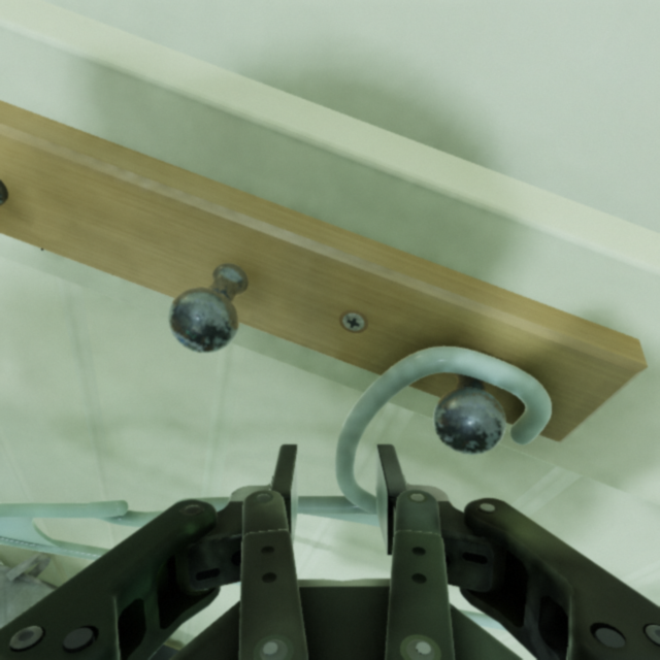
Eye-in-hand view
Question: what's the real distance the light blue clothes hanger near (448, 361) to the surface at (185, 505)
Answer: 8 centimetres

Question: What is the depth value of the light blue clothes hanger near (448, 361)?
Answer: 13 centimetres

Question: How far into the scene is the surface at (185, 505), counting from the camera?
Answer: 14 centimetres

Question: How much distance separates the camera from the surface at (85, 302)?
Answer: 23 centimetres

Question: Which is farther from the spot the photo was taken from, the surface at (356, 637) or the surface at (153, 100)?
Answer: The surface at (153, 100)

Question: Tell me if the surface at (483, 467) is nearer to the camera than 50 centimetres. (Y/N)
Answer: Y

Question: Which is at a greater distance from the camera, the surface at (343, 374) or the surface at (583, 27)?
Answer: The surface at (343, 374)

Question: What's the spatial distance between the surface at (583, 27) and the surface at (343, 374)?
Answer: 13 centimetres

